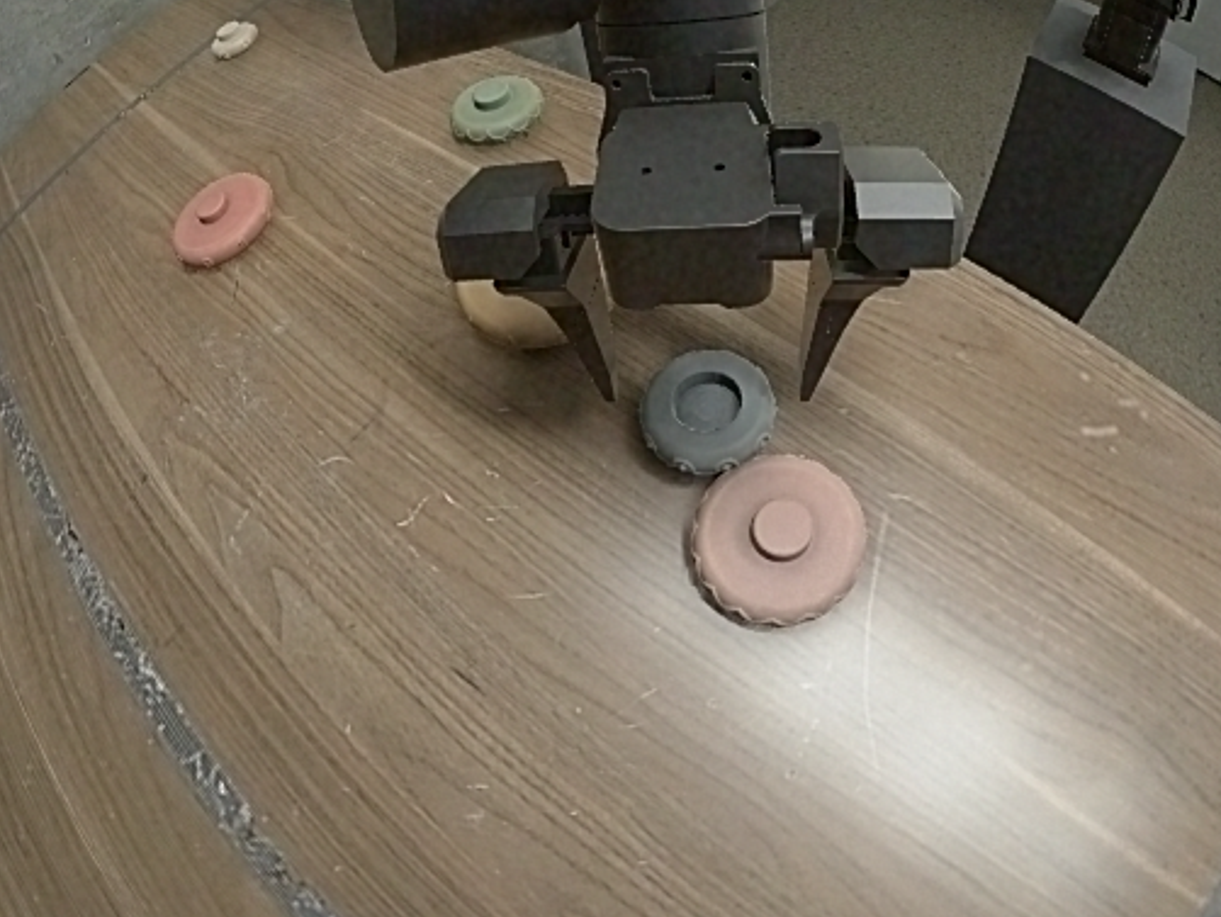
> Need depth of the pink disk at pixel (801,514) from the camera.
approx. 27.8 cm
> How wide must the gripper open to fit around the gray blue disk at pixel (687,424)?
approx. 5.9 cm
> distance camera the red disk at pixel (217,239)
approx. 45.9 cm
